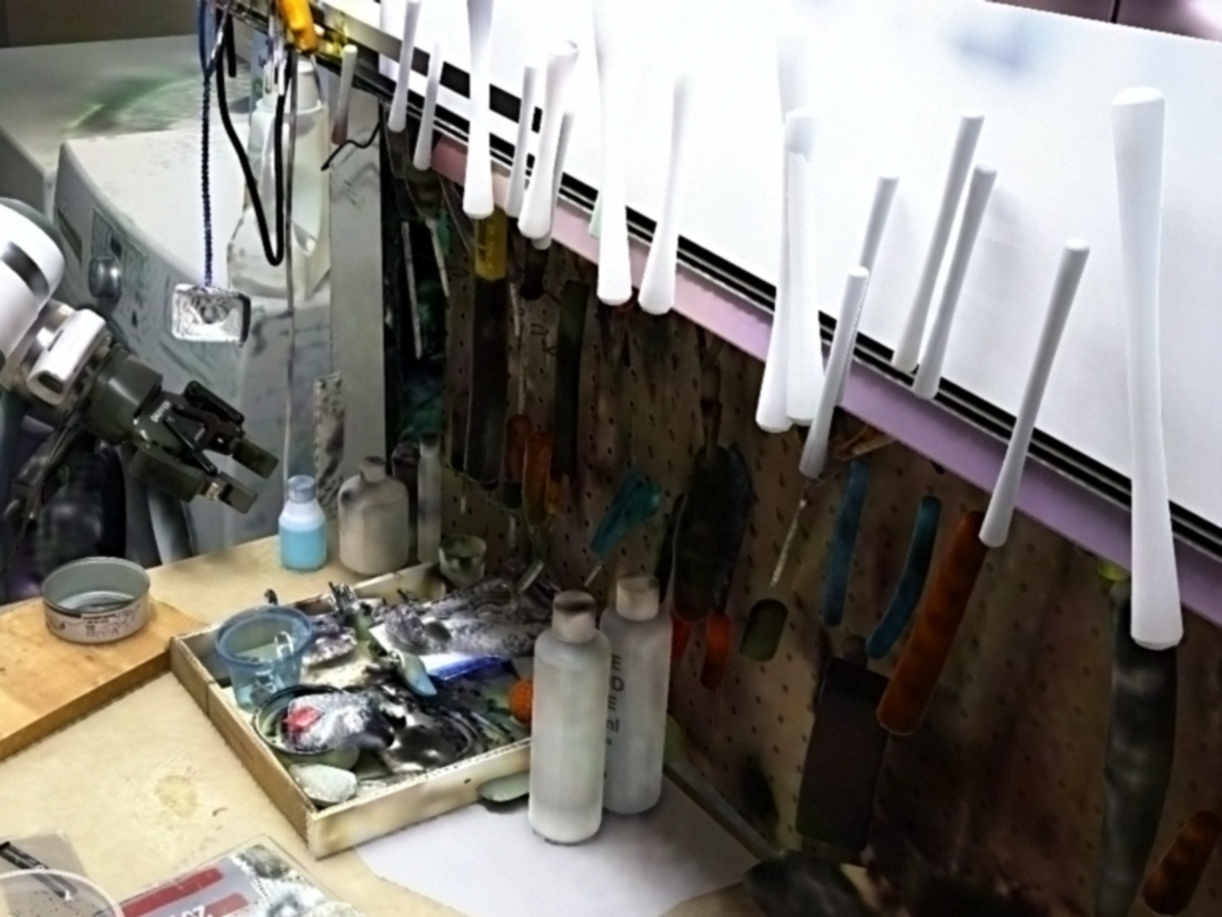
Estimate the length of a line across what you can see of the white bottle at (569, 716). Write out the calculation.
True size: about 5.0 cm
Endpoints: (532, 715), (607, 718)
Apparent size = sqrt((607 - 532)^2 + (718 - 715)^2) = 75 px
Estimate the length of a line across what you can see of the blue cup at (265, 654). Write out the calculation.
True size: about 7.0 cm
Endpoints: (228, 670), (312, 634)
Apparent size = sqrt((312 - 228)^2 + (670 - 634)^2) = 91 px
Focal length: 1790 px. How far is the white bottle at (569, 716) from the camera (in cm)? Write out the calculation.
Distance = focal length * true size / apparent size = 1790 * 5.0 / 75 = 119.3 cm
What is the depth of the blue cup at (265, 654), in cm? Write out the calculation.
Distance = focal length * true size / apparent size = 1790 * 7.0 / 91 = 137.7 cm
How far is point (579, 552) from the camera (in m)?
1.430
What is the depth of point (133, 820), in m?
1.260
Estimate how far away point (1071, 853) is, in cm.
100.0
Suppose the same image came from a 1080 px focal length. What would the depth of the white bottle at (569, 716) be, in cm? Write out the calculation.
Distance = focal length * true size / apparent size = 1080 * 5.0 / 75 = 72.0 cm
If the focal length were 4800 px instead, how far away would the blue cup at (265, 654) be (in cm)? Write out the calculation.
Distance = focal length * true size / apparent size = 4800 * 7.0 / 91 = 369.2 cm
